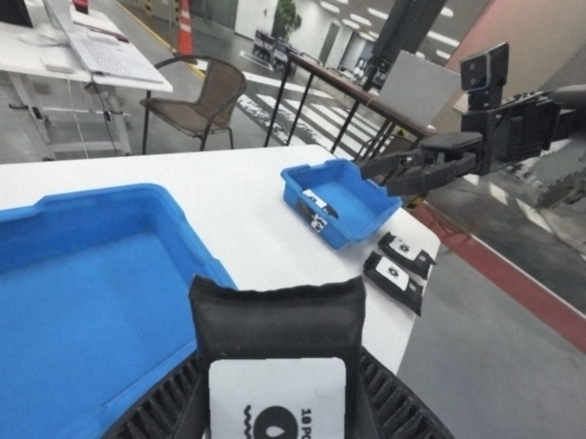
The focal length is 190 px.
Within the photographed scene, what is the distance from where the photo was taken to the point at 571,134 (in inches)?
11.33

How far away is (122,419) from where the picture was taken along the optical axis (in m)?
0.07

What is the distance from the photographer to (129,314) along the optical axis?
23.2 cm

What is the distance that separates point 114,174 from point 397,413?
0.50 metres

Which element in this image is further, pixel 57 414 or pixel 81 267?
pixel 81 267

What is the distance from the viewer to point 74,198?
228 millimetres

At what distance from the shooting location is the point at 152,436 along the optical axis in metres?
0.07

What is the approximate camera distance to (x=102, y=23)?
1086mm

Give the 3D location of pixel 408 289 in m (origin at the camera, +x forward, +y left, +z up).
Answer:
(0.381, -0.226, -0.136)

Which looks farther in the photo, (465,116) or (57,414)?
(465,116)

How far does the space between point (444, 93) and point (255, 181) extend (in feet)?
3.60

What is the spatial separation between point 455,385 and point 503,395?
0.37 meters

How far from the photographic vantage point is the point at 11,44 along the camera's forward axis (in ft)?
2.10

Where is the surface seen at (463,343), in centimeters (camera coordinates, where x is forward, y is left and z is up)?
(137.6, -120.4, -87.6)

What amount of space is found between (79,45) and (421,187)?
133.9 cm

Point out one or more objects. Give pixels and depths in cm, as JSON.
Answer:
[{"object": "white laptop", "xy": [117, 66], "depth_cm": 77.9}, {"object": "chair", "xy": [205, 120], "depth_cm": 142.1}, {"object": "black packet", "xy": [391, 284], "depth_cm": 38.3}]

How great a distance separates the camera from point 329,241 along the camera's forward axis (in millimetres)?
432

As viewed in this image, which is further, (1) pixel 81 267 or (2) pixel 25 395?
(1) pixel 81 267
